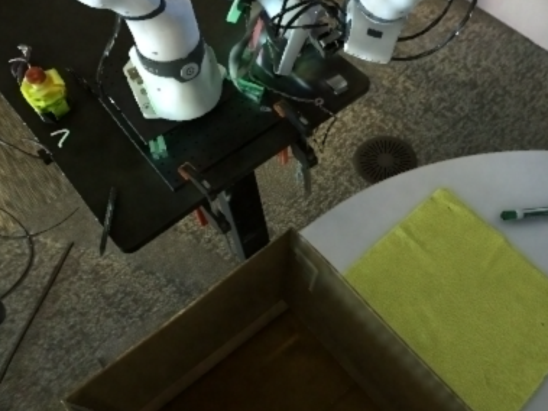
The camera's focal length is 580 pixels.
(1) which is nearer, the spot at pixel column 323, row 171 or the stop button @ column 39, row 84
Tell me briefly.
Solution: That's the stop button @ column 39, row 84.
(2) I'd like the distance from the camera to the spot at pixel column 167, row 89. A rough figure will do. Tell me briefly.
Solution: Close to 1.1 meters.
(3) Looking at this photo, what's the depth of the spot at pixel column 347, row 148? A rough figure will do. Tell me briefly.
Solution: The camera is 2.1 meters from the spot at pixel column 347, row 148.
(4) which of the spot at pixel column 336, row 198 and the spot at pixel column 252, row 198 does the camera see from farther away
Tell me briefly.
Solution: That's the spot at pixel column 336, row 198.
